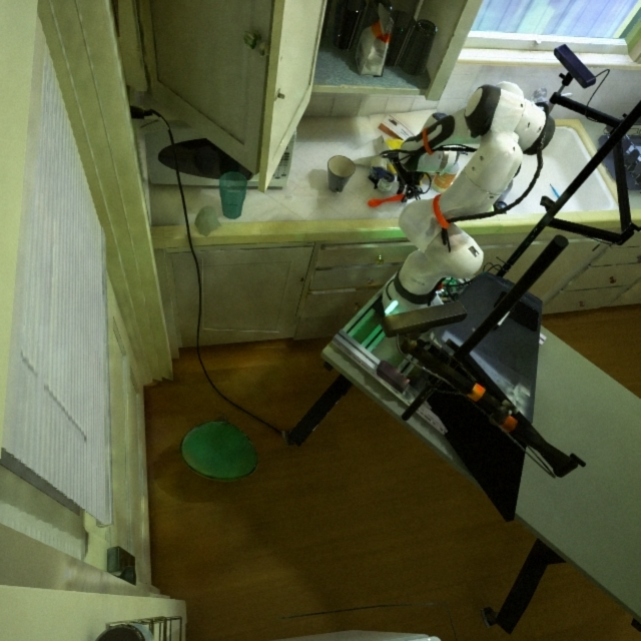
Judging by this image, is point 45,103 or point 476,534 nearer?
point 45,103

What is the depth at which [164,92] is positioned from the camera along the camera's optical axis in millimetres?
1397

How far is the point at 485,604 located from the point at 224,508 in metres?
1.149

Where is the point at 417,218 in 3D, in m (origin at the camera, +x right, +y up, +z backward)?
(0.250, 0.263, -1.355)

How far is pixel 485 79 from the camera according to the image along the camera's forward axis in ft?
6.673

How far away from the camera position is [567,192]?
1378mm

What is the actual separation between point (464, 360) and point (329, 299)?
1.065 m

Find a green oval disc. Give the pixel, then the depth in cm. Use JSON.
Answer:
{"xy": [206, 449], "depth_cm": 204.2}

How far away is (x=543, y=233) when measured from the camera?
82.01 inches

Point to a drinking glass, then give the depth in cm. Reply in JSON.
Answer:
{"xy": [420, 48], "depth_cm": 160.0}

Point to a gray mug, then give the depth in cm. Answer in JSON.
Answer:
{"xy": [340, 178], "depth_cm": 177.7}

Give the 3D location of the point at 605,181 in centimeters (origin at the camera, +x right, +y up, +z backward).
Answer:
(118.6, 57.7, -217.9)

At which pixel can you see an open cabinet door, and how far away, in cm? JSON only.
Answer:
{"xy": [281, 106], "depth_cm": 124.5}

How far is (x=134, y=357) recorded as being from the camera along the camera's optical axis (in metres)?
2.082

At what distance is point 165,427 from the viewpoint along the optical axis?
7.470 ft

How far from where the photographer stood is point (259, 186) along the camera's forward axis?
1352mm

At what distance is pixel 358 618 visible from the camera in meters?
2.060

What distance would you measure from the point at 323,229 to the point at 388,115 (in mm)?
640

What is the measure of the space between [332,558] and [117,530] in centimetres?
103.6

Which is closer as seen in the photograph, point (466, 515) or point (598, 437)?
point (598, 437)
